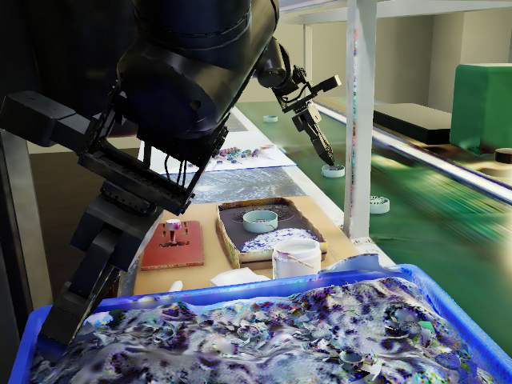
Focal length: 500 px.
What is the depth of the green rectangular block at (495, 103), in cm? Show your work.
True span ~ 27.8 cm
Edges: (491, 154), (499, 63)
Span in pixels = sqrt((499 - 491)**2 + (154 - 63)**2) = 91 px
Distance from the camera = focal length * true span / span in pixels = 500 * 27.8 / 91 = 152.7 cm
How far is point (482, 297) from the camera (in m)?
0.756
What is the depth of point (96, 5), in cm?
54.7
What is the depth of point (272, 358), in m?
0.468
